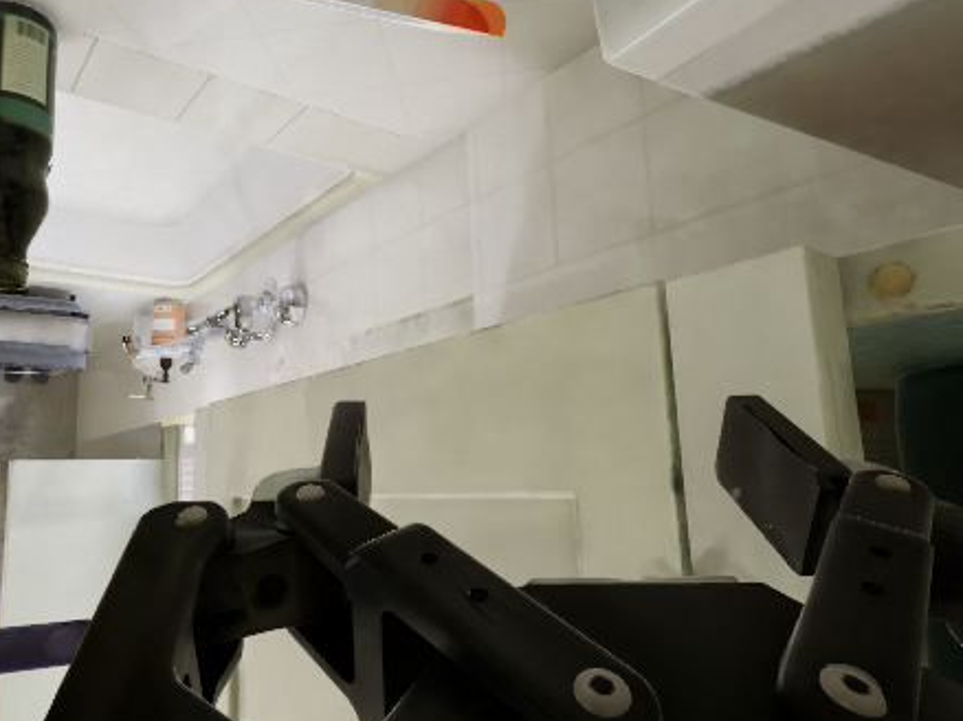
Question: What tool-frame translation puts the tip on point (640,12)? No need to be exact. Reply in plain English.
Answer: Move 5cm to the right, 10cm up and 10cm forward.

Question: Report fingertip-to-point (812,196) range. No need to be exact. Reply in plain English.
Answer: It measures 44cm.

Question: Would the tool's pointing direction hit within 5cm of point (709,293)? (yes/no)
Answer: No

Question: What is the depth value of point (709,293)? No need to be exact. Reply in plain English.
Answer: Roughly 23cm.

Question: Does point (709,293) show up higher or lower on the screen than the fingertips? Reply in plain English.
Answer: In the photo, point (709,293) appears higher than the fingertips.

